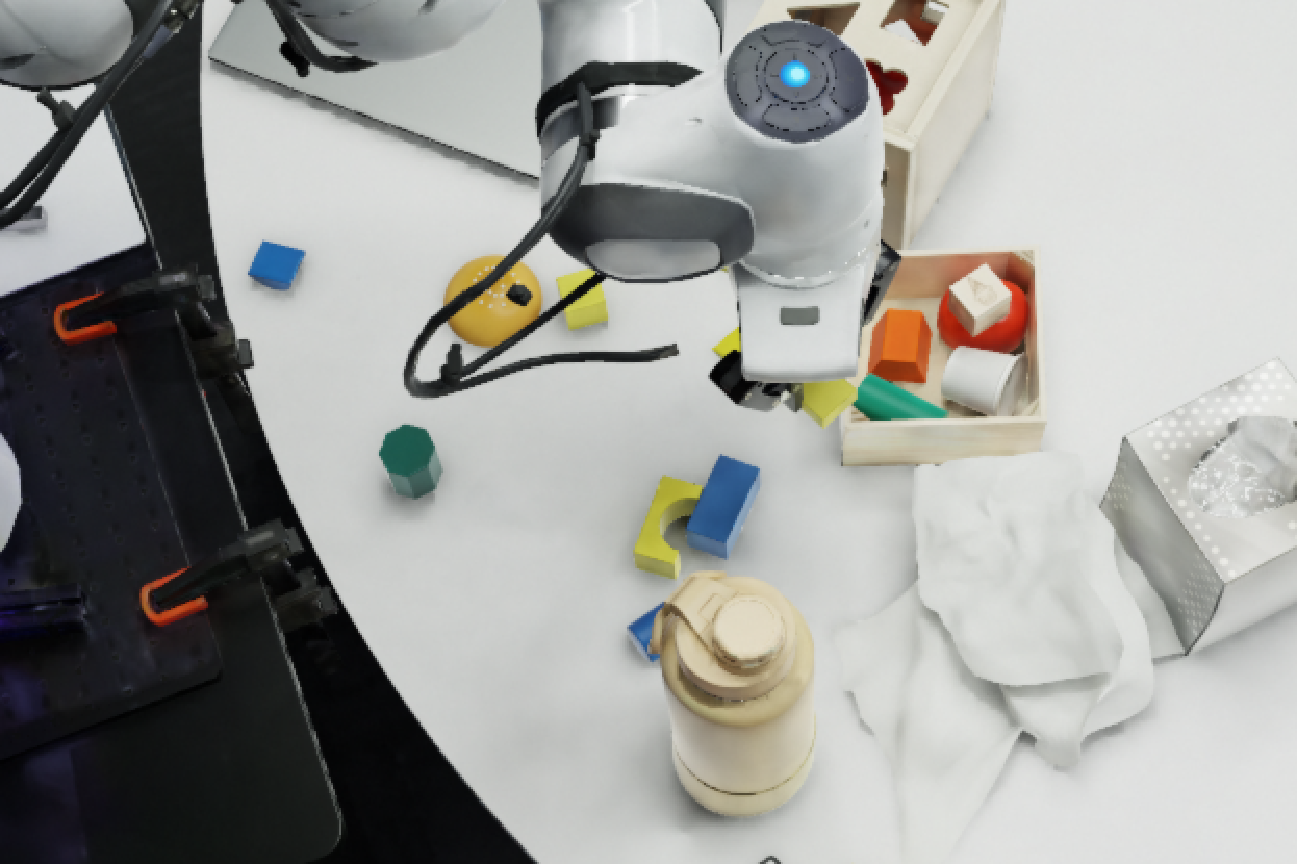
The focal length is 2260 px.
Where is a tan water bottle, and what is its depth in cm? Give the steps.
Pixel: (767, 767)
Edge pixels: (670, 720), (813, 701)
Size in the image = √((813 - 670)² + (720 - 701)²) = 144 px
True size ≈ 8.7 cm
Distance from the camera = focal length × true size / size in the image = 2260 × 8.7 / 144 = 136.5 cm
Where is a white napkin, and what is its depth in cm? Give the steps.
Pixel: (1069, 656)
Edge pixels: (980, 455), (1080, 748)
Size in the image = √((1080 - 980)² + (748 - 455)²) = 310 px
True size ≈ 20.1 cm
Distance from the camera = focal length × true size / size in the image = 2260 × 20.1 / 310 = 146.5 cm
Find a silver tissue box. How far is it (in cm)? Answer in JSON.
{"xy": [1264, 540], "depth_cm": 136.1}
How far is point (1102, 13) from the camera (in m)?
1.634
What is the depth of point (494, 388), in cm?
162.5
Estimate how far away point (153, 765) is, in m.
1.431
